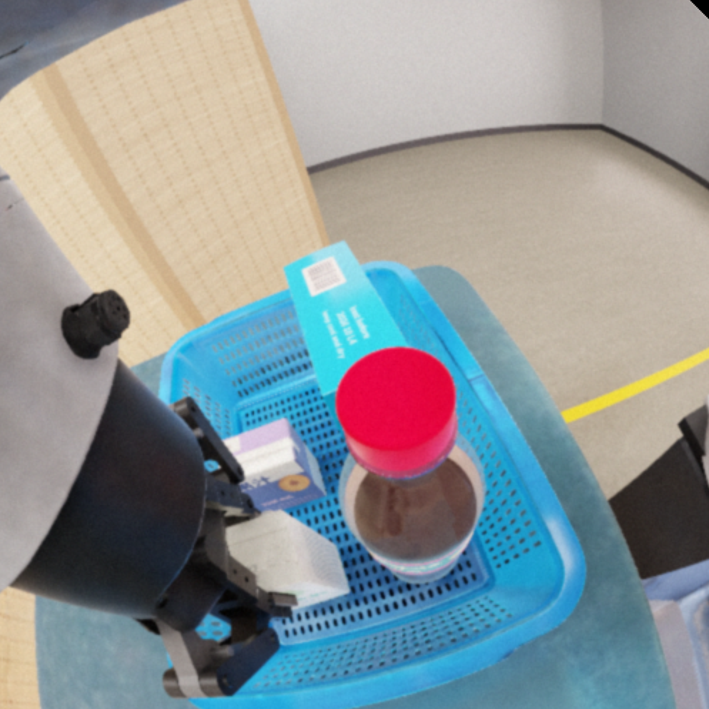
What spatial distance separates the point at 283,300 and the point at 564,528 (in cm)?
30.8

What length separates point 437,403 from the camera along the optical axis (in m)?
0.081

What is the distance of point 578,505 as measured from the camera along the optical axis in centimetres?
25.8

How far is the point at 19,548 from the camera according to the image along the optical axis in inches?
1.31

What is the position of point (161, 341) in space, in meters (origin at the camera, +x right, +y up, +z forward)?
(-0.553, 0.044, 0.924)

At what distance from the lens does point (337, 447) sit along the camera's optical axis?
345 millimetres

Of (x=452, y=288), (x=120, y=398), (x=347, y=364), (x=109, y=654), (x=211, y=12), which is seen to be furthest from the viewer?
(x=211, y=12)

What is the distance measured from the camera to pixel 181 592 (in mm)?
86

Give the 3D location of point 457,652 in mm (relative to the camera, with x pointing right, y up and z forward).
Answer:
(57, -155, 135)

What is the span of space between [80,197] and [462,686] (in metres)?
1.015

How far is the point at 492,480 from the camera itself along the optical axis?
22.6 cm

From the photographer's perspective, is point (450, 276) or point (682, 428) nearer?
point (682, 428)

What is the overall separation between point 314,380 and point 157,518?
337 millimetres

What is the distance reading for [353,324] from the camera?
21.5cm

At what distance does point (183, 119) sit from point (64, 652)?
103.7cm

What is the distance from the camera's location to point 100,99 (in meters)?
0.491

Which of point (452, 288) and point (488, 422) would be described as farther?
point (452, 288)
